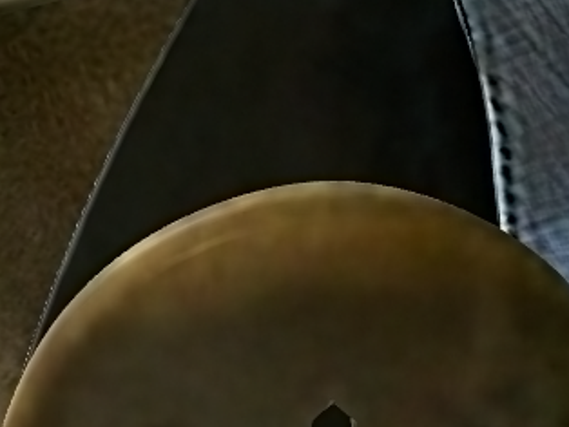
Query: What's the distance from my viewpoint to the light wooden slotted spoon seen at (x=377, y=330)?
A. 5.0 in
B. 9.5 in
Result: A
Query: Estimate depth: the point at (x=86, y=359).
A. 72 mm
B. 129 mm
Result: B
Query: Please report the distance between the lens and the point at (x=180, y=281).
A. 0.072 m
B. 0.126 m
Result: B
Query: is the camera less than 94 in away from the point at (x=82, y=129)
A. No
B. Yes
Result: B
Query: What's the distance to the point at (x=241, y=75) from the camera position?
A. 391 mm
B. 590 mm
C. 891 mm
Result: A
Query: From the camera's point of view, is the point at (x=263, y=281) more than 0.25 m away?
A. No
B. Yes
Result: A
